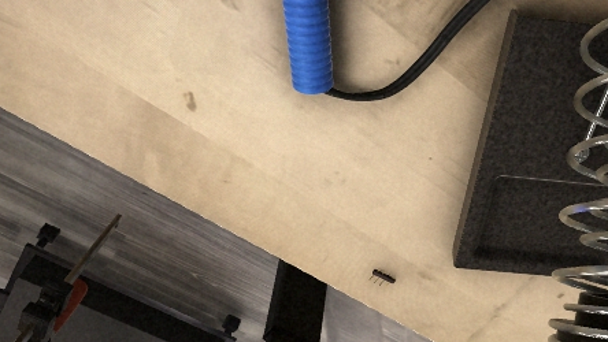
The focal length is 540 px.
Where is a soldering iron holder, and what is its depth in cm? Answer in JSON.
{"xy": [547, 200], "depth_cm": 25.1}
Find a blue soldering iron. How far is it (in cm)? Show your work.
Pixel: (303, 49)
Opposite edges: (287, 41), (331, 38)
Size in pixels = √((331 − 287)² + (41 − 38)²) = 44 px
Physical size ≈ 1.6 cm
Depth = focal length × physical size ÷ size in pixels = 540 × 1.6 ÷ 44 = 19.6 cm
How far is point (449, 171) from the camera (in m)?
0.26
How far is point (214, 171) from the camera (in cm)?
25.7
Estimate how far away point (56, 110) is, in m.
0.24
